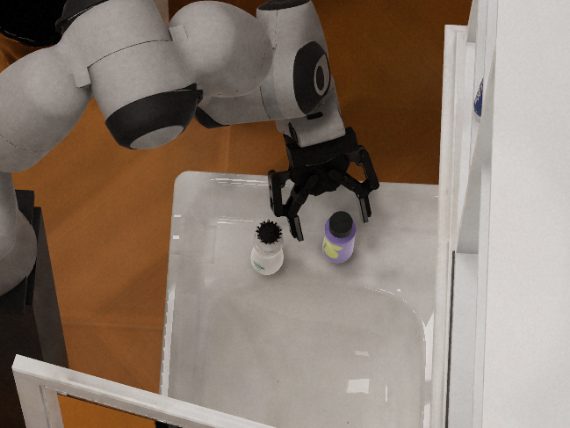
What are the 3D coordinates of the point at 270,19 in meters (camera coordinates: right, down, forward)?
(-0.019, -0.253, 4.327)

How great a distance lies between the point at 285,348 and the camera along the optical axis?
4608 mm

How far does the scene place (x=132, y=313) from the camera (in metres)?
5.325

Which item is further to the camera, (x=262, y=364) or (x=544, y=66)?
(x=262, y=364)

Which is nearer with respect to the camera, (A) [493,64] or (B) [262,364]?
(A) [493,64]

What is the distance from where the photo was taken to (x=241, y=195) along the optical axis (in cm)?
456.3

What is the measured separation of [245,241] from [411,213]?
231mm

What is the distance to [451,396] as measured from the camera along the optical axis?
401.1 cm

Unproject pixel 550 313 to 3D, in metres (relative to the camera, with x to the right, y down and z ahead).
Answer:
(0.267, 0.100, 3.348)

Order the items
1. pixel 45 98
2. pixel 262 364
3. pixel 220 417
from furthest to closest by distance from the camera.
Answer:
pixel 262 364 > pixel 45 98 > pixel 220 417

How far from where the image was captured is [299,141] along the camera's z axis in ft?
14.261

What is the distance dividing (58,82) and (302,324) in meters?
0.798

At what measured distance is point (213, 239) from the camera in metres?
4.568

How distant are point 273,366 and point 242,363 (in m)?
0.050

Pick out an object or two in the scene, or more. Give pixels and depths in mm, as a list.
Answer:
- shampoo bottle (344,249): 4502 mm

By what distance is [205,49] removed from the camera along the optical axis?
395.8cm

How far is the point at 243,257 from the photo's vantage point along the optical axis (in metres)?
4.561

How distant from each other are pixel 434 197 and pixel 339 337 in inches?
9.39
